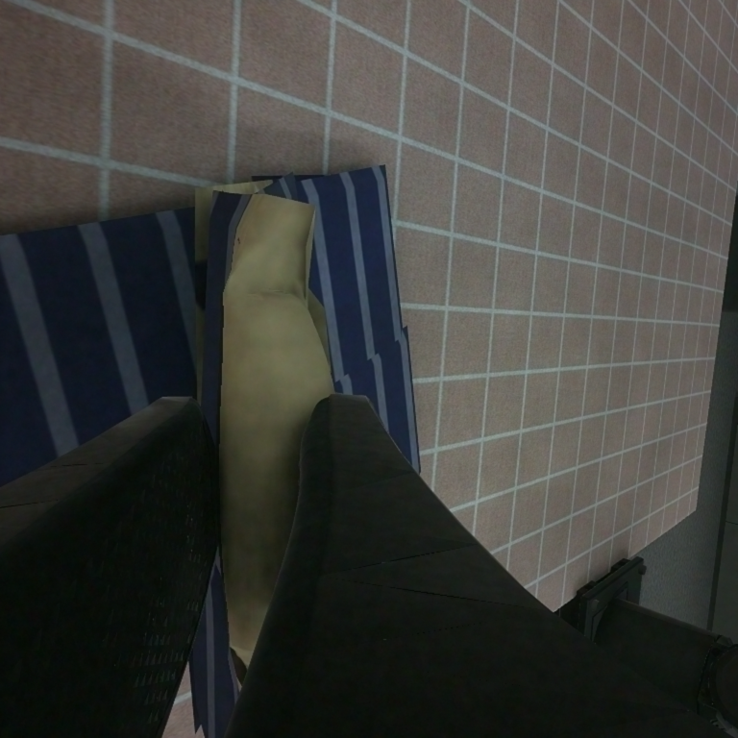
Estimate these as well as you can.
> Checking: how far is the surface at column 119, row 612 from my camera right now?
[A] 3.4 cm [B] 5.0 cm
[B]
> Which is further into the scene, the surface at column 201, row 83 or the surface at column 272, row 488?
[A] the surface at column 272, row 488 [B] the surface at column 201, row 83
[B]
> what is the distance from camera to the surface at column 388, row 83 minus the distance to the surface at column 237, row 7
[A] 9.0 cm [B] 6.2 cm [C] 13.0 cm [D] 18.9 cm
[B]
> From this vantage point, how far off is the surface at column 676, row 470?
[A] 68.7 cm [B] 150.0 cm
[A]
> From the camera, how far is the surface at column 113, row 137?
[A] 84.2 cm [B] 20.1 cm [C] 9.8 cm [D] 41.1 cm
[B]
